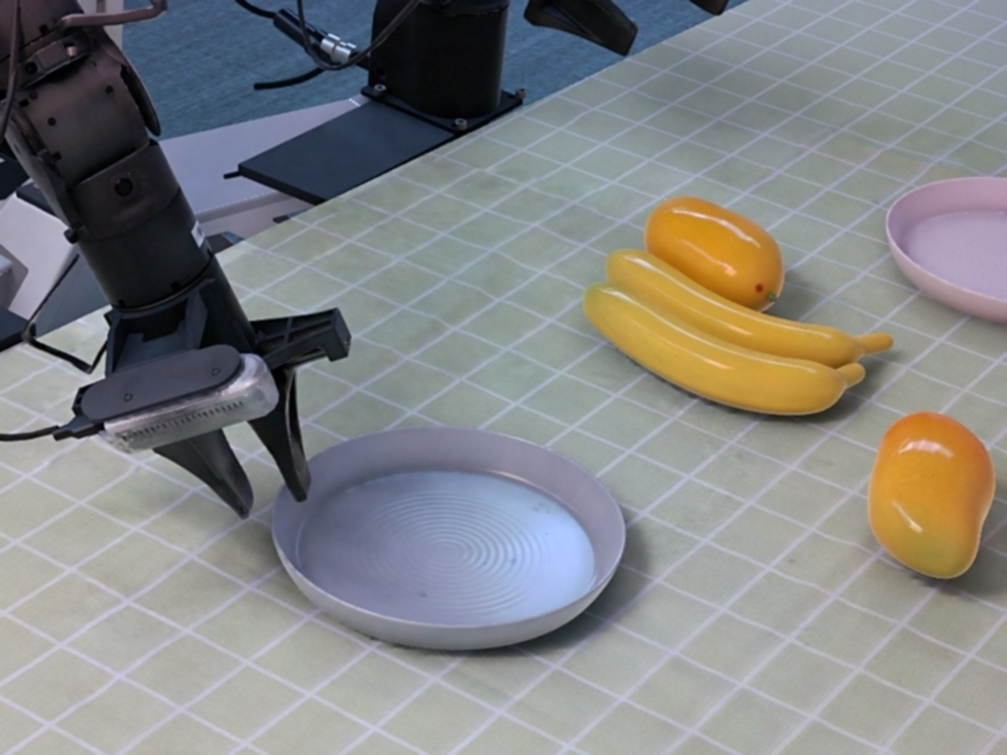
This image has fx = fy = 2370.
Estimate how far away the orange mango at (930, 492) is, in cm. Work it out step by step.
Real span ≈ 6.4 cm
Opposite edges: (871, 475), (988, 510)
Span in the image = √((988 - 871)² + (510 - 475)²) = 122 px
Distance from the camera = focal length · real span / span in the image = 2370 · 6.4 / 122 = 124.3 cm
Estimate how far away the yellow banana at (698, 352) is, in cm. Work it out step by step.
Real span ≈ 16.6 cm
Opposite edges: (585, 314), (837, 399)
Span in the image = √((837 - 585)² + (399 - 314)²) = 266 px
Distance from the camera = focal length · real span / span in the image = 2370 · 16.6 / 266 = 147.9 cm
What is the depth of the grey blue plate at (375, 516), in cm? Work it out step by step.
Real span ≈ 18.4 cm
Opposite edges: (272, 537), (626, 537)
Span in the image = 626 - 272 = 354 px
Distance from the camera = focal length · real span / span in the image = 2370 · 18.4 / 354 = 123.2 cm
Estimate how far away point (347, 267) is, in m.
1.509
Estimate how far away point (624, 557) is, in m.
1.254
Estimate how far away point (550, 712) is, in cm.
113.8
